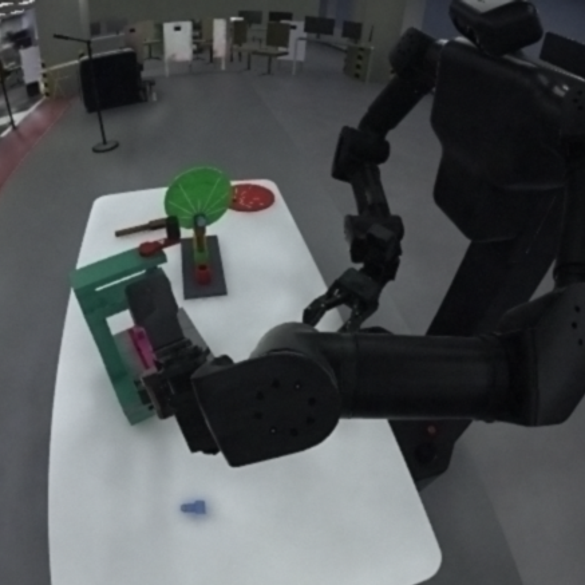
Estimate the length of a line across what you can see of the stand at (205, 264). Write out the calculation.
Real span ≈ 9.6 cm
Endpoints: (182, 267), (222, 263)
Span in pixels = √((222 − 182)² + (267 − 263)²) = 40 px
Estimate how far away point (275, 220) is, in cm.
104.5
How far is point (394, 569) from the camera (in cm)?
46.6
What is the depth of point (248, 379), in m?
0.253
